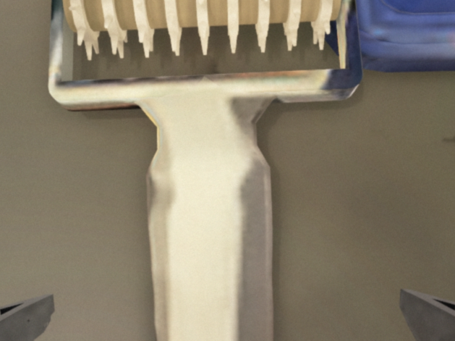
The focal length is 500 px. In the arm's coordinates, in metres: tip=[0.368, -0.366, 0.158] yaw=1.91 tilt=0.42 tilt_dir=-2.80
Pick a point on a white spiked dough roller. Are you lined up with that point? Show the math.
White spiked dough roller: at (205, 276)
Spot straight below the gripper: (227, 290)
Error right in the picture ≈ -0.007 m
Error up in the picture ≈ 0.005 m
Picture right, in the arm's axes = (cos(yaw), sin(yaw)) = (cos(1.91), sin(1.91)) = (-0.333, 0.943)
Picture up, in the arm's axes = (-sin(yaw), cos(yaw)) = (-0.943, -0.333)
Move = error right * picture right + error up * picture up = -0.007 * (-0.333, 0.943) + 0.005 * (-0.943, -0.333) = (-0.002, -0.008) m
Target = tip + move = (0.368, -0.366) + (-0.002, -0.008) = (0.366, -0.374) m
Length of the move = sqrt((-0.002)^2 + (-0.008)^2) = 0.008 m
Lined up (within 0.02 m)? 0.008 < 0.02, so yes
